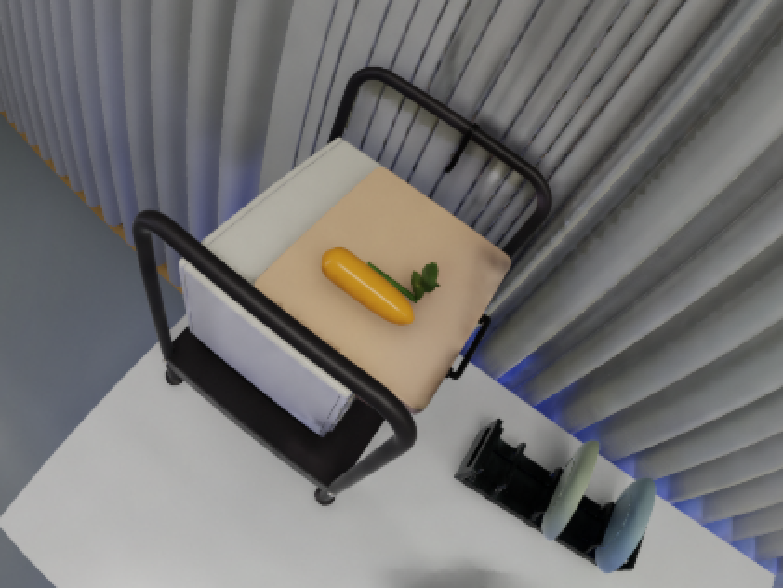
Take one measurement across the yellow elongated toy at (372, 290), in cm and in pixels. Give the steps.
Actual span ≈ 12.2 cm
Endpoints: (323, 253), (412, 320)
Span in the image = √((412 − 323)² + (320 − 253)²) = 111 px
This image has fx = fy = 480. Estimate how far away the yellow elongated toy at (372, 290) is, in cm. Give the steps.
Depth = focal length × actual span / span in the image = 480 × 12.2 / 111 = 52.8 cm
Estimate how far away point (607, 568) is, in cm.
70.2
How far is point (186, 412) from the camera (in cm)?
71.1
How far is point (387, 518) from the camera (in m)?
0.74
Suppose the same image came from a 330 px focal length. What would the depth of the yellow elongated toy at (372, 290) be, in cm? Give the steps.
Depth = focal length × actual span / span in the image = 330 × 12.2 / 111 = 36.3 cm
